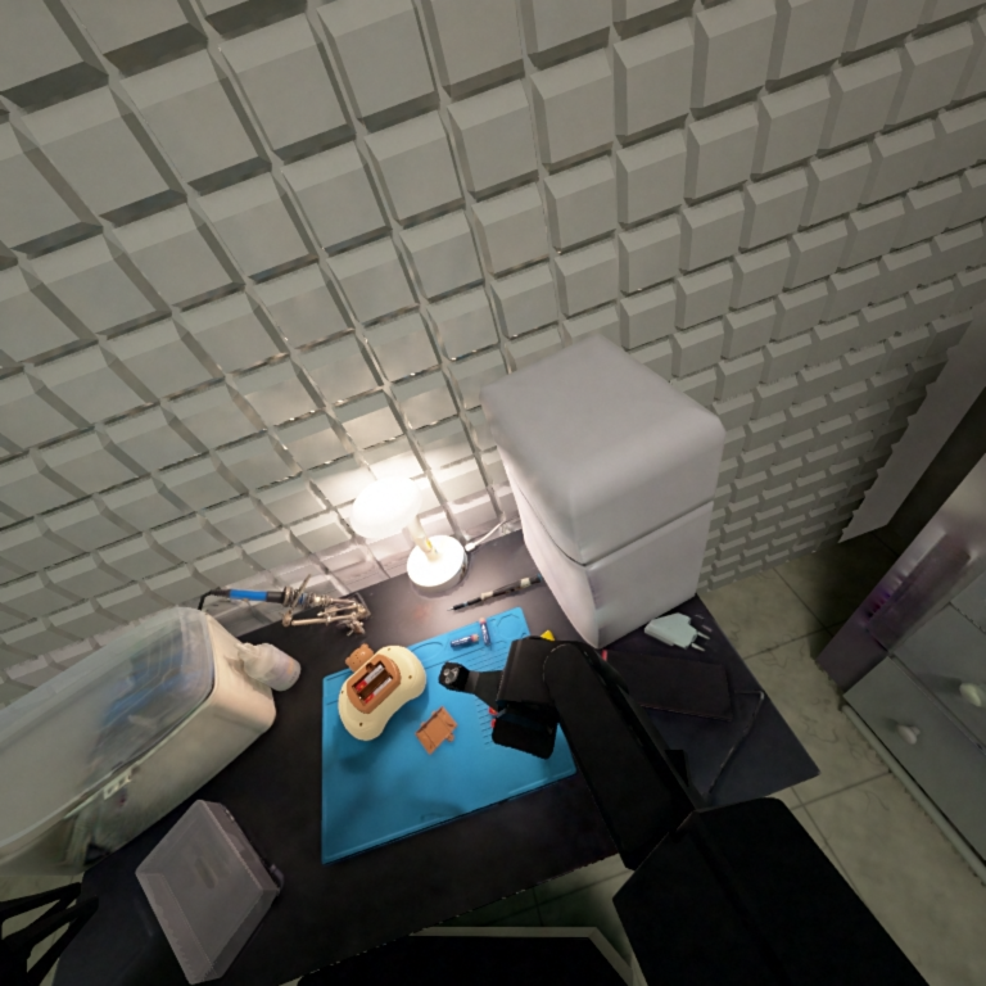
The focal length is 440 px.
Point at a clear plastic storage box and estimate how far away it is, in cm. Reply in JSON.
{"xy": [209, 867], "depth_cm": 51.5}
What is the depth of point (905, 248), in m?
0.648
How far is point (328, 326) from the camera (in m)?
0.497
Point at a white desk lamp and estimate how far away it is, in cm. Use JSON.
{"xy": [384, 514], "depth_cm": 57.6}
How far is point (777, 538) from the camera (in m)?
1.163
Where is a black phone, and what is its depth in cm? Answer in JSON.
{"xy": [642, 674], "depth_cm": 57.0}
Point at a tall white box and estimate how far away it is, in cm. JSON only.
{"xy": [627, 505], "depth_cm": 40.6}
